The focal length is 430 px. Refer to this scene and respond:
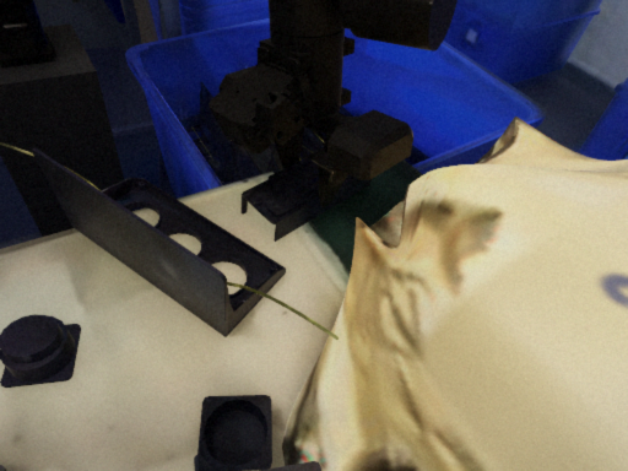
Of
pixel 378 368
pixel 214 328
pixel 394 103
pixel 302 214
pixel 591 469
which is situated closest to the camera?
pixel 591 469

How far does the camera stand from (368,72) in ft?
3.34

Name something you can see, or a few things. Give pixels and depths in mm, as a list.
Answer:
- dark flanged cylinder (43, 346): 275 mm
- dark angled panel (150, 242): 291 mm

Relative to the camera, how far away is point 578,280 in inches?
7.44

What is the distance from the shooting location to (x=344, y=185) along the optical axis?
42.5cm

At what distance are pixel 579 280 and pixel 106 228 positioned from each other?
311 millimetres

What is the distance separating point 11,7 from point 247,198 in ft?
1.26

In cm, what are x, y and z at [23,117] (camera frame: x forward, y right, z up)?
(54.1, -36.9, 15.1)

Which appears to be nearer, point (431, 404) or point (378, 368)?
point (431, 404)

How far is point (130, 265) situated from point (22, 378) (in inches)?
4.19

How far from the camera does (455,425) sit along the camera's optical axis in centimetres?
20.1

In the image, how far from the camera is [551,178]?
0.790 feet

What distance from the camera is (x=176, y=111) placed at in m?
0.83

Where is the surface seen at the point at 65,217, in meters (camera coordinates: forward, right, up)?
(0.678, -0.396, 0.028)

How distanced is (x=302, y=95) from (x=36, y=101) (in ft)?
1.35

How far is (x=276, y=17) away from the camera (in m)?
0.30

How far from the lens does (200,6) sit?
3.247 ft

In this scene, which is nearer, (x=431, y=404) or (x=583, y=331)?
(x=583, y=331)
